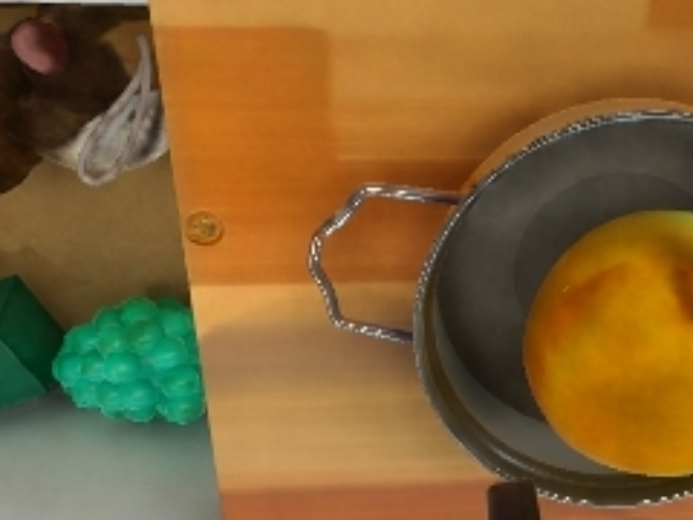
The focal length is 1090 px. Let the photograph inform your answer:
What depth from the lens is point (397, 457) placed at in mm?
289

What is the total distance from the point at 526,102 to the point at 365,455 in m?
0.103

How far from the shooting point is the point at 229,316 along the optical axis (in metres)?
0.273

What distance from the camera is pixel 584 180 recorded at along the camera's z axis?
25.1 centimetres

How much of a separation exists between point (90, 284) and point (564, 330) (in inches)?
8.53

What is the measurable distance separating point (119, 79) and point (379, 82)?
0.266 feet

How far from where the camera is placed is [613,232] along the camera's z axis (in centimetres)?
22.2

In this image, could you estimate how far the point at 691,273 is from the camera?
0.682 ft

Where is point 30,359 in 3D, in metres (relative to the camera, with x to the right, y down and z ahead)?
(-0.099, 0.033, 0.374)

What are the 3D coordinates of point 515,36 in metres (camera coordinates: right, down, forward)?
(0.037, -0.049, 0.240)

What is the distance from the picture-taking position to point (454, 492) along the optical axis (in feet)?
0.961

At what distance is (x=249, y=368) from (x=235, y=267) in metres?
0.028

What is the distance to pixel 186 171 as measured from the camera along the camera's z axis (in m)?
0.258

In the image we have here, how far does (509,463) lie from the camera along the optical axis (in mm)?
256
